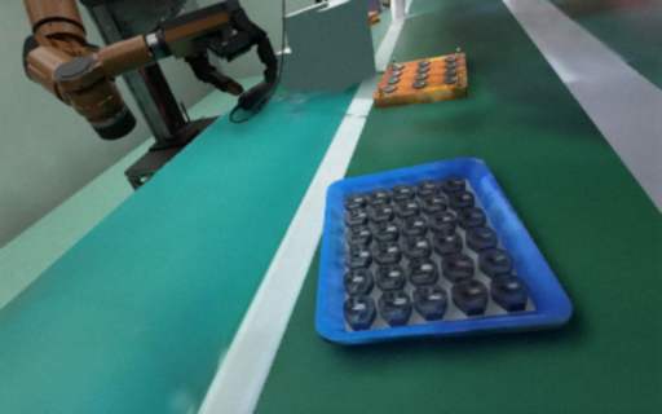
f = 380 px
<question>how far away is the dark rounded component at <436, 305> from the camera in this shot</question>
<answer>269 mm from the camera.</answer>
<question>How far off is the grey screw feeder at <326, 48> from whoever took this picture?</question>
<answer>Roughly 718 mm from the viewpoint.</answer>
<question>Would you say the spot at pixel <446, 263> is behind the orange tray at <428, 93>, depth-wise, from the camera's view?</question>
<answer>no</answer>
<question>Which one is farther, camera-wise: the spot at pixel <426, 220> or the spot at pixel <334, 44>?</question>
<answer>The spot at pixel <334, 44>, I'd say.</answer>
